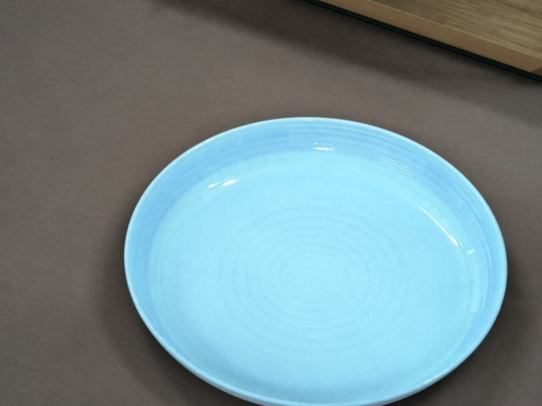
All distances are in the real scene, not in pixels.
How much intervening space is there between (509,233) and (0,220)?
10.15 inches

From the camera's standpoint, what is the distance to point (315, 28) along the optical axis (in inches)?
42.46

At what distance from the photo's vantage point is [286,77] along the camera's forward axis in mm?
1051

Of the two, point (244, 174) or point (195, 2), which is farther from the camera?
point (195, 2)

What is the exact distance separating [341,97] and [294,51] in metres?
0.043

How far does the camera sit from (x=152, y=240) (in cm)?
95.6

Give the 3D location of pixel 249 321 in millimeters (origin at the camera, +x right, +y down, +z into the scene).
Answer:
(-11, 57, 929)

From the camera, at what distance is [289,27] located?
1078 millimetres

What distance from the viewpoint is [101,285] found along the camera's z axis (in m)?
0.947

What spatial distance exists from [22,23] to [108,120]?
9.0cm

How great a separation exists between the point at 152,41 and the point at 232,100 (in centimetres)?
6.4

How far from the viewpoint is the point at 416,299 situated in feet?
3.091

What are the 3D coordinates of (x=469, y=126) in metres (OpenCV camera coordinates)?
(0.106, -0.041, 1.030)

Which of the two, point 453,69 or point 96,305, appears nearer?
point 96,305

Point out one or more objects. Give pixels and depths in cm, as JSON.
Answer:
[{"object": "light blue plate", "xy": [268, 243], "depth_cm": 96.3}]

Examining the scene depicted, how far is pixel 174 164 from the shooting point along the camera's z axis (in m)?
0.972

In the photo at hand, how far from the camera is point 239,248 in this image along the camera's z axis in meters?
0.960

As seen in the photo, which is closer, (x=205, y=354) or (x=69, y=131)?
(x=205, y=354)
